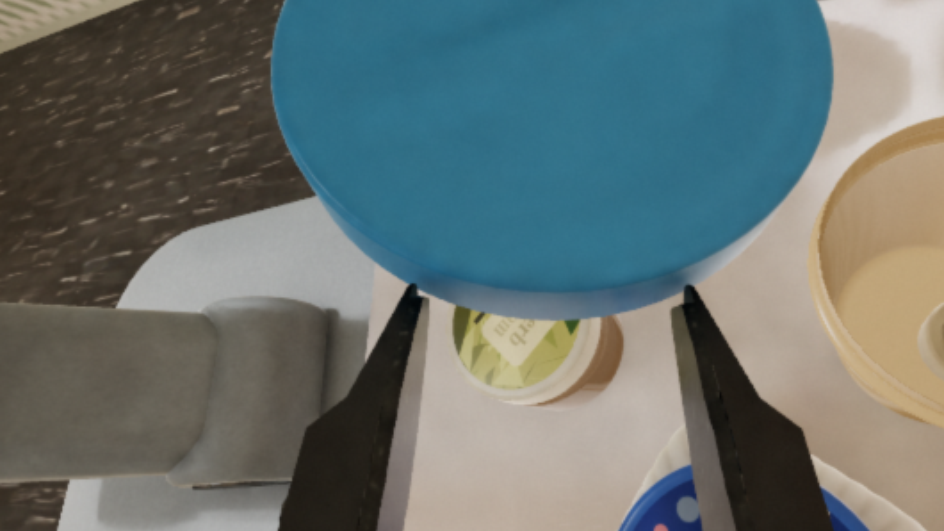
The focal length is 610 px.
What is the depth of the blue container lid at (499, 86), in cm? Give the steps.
Real size ≈ 12.4 cm
Endpoints: (271, 86), (833, 86)
Size in the image = 833 - 271 = 562 px
Distance from the camera = focal length * real size / size in the image = 610 * 12.4 / 562 = 13.5 cm
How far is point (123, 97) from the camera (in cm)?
164.9
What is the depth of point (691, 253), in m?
0.116
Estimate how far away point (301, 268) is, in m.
0.810
